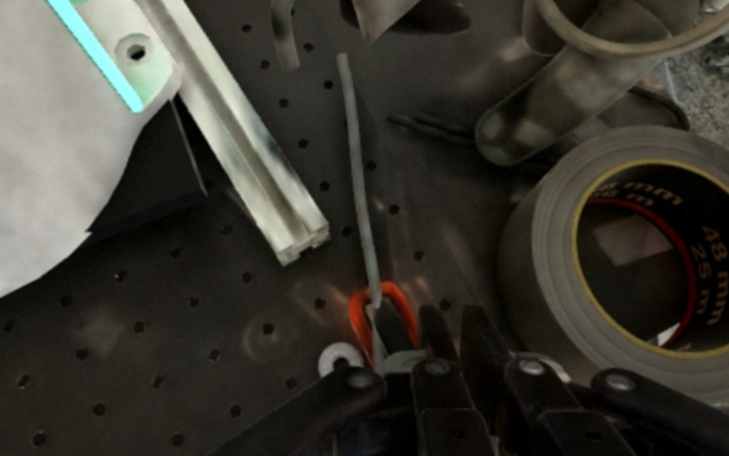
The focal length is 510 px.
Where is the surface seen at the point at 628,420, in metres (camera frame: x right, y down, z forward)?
(0.056, 0.040, 0.110)

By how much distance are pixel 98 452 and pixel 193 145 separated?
14.1 cm

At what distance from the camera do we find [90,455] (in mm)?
213

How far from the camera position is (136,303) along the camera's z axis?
0.759ft

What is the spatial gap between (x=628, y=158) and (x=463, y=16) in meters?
0.097

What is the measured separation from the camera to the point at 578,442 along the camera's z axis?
0.090 m

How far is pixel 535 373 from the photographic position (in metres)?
0.119

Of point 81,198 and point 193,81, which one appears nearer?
point 81,198

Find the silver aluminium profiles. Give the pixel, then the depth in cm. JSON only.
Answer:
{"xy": [280, 208], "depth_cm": 22.7}

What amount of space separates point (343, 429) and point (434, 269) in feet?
0.447

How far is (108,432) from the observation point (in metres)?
0.216

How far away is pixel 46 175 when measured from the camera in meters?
0.181

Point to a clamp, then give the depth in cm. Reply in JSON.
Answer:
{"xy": [395, 319], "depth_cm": 21.4}

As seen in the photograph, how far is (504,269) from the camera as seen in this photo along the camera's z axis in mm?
237

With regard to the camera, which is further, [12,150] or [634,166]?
[634,166]

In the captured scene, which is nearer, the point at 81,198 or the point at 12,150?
the point at 12,150

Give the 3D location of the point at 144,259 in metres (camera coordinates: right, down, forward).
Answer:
(-0.101, 0.014, 0.237)

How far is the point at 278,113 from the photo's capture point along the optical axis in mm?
260

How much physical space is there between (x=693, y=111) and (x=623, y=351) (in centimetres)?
131.8
